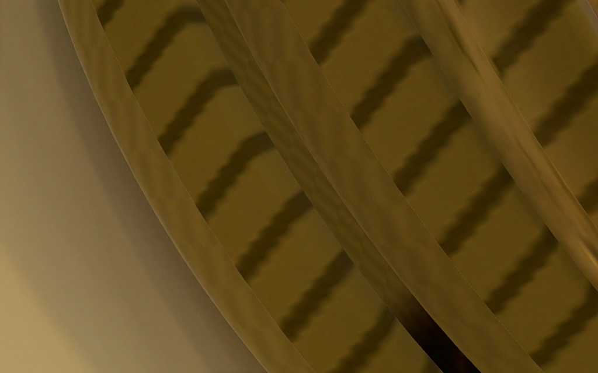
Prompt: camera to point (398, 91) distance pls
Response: 0.403 m

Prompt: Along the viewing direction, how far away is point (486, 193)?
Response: 0.402 m

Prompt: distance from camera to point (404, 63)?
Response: 0.401 m

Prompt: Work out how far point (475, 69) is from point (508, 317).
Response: 0.064 m

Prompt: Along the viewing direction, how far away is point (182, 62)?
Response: 0.423 m

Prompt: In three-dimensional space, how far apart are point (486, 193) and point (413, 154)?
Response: 0.020 m

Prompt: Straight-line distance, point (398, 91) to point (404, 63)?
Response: 0.007 m

